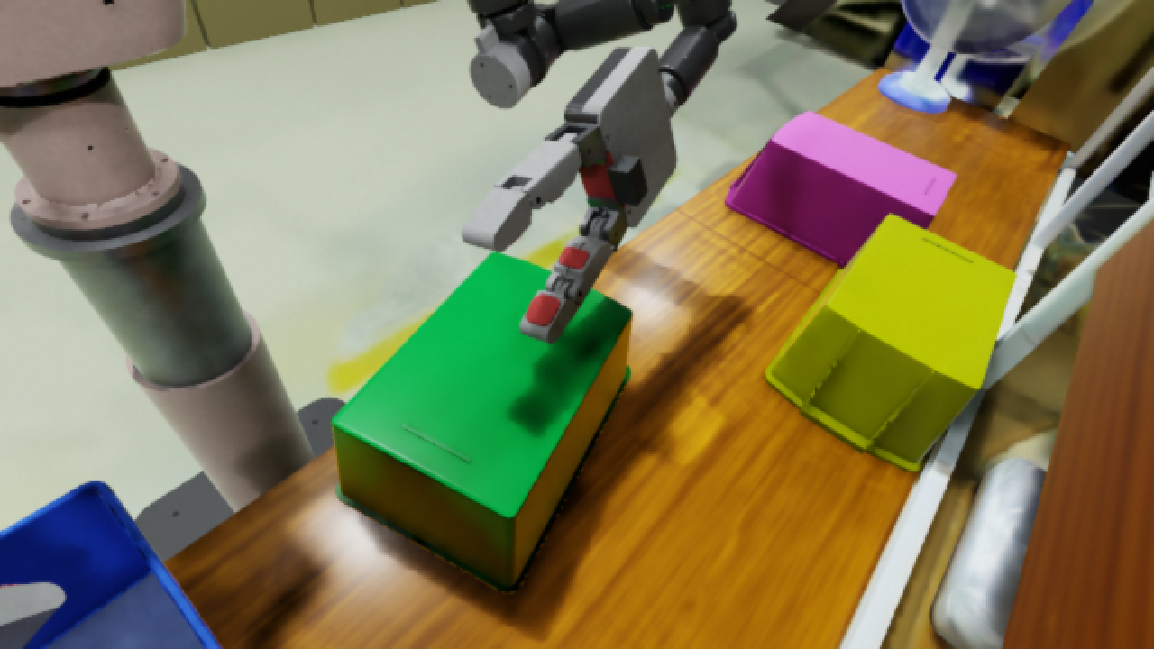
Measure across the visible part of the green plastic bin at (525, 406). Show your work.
Physical size: about 24.3 cm
Edges: (389, 358), (585, 460)
Size in pixels = sqrt((585 - 389)^2 + (460 - 358)^2) = 221 px
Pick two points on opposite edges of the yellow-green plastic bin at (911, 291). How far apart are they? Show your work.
Physical size: about 23.1 cm
Edges: (827, 285), (975, 393)
Size in pixels = sqrt((975 - 827)^2 + (393 - 285)^2) = 183 px
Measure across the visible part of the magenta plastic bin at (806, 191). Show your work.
Physical size: about 23.7 cm
Edges: (809, 250), (866, 135)
Size in pixels = sqrt((866 - 809)^2 + (250 - 135)^2) = 128 px
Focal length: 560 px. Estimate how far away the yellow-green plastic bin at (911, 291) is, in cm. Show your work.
Depth = focal length * physical size / size in pixels = 560 * 23.1 / 183 = 70.7 cm
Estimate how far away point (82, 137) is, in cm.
49.3
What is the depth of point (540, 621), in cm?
53.2
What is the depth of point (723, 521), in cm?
62.4
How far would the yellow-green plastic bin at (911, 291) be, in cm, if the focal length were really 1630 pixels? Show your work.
Depth = focal length * physical size / size in pixels = 1630 * 23.1 / 183 = 205.8 cm
